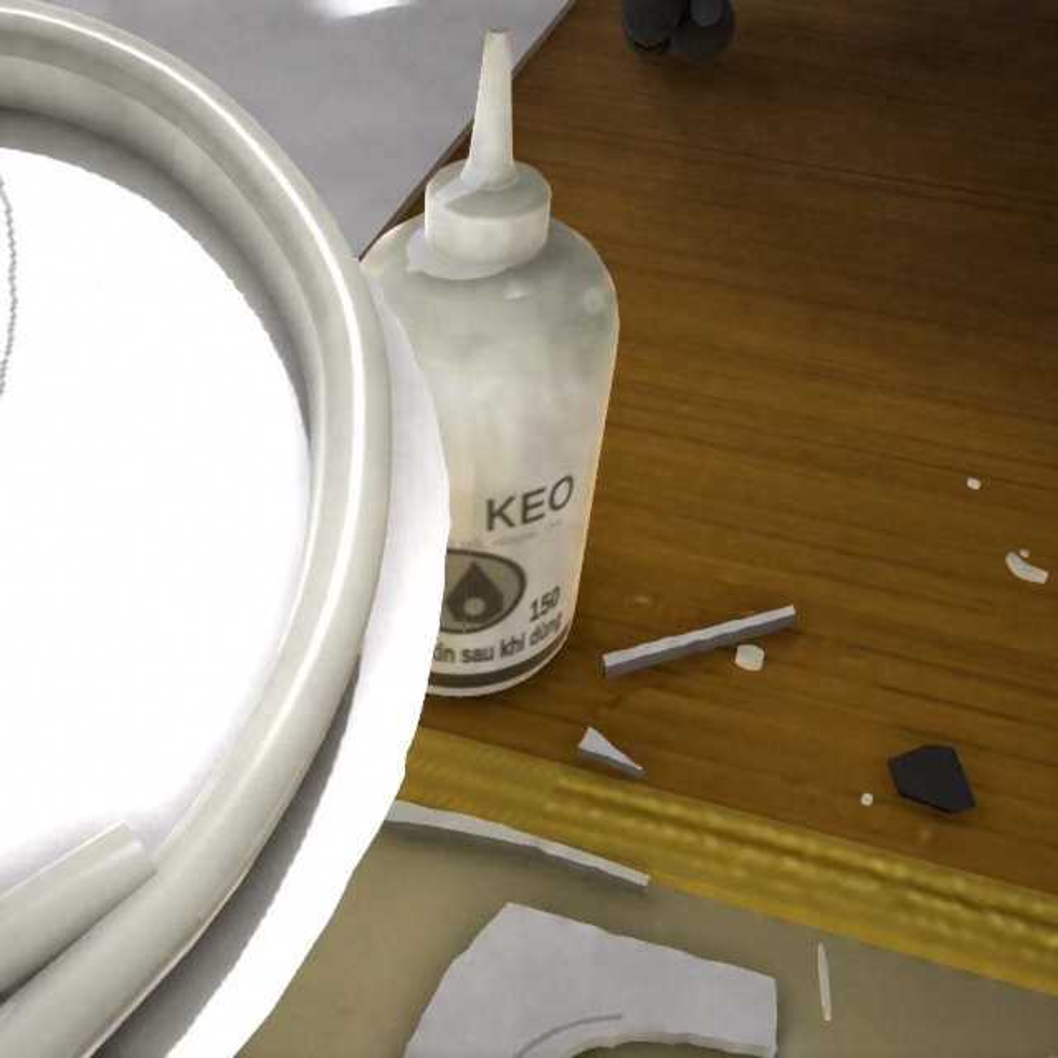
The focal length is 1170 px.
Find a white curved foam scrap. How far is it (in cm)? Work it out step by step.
Location: (590, 994)
Endpoints: (441, 980), (775, 980)
Apparent span = 775 - 441 = 334 px
Physical span ≈ 6.1 cm
Depth = focal length · physical span / apparent span = 1170 · 6.1 / 334 = 21.4 cm
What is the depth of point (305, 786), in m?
0.097
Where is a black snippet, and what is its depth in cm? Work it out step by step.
Location: (933, 766)
Endpoints: (917, 747), (942, 811)
Apparent span = √((942 - 917)² + (811 - 747)²) = 69 px
Physical span ≈ 1.5 cm
Depth = focal length · physical span / apparent span = 1170 · 1.5 / 69 = 25.4 cm
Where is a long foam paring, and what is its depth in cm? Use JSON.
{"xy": [503, 837], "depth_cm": 23.6}
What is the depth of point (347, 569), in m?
0.097
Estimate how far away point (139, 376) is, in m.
0.110
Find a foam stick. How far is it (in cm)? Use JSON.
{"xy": [612, 665], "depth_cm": 26.5}
